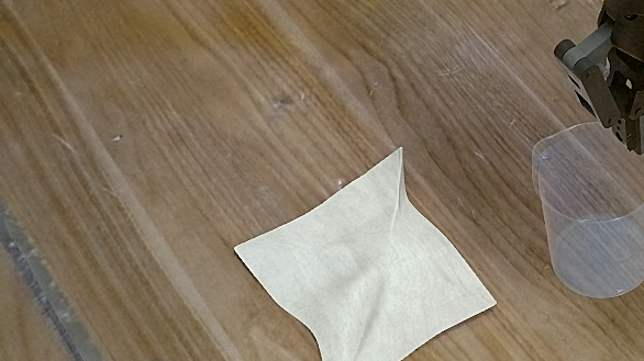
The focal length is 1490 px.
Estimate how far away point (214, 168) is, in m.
1.081
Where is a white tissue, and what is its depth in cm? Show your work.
Position in the image: (306, 257)
Edges: (300, 321), (443, 235)
Span in the image = sqrt((443 - 300)^2 + (321 - 235)^2) = 167 px
Physical span: about 11.4 cm
Depth = focal length * physical span / span in the image = 1490 * 11.4 / 167 = 101.7 cm
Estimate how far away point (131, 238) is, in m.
1.052
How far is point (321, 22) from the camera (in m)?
1.157
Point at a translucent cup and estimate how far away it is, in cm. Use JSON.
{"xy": [586, 205], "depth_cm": 100.2}
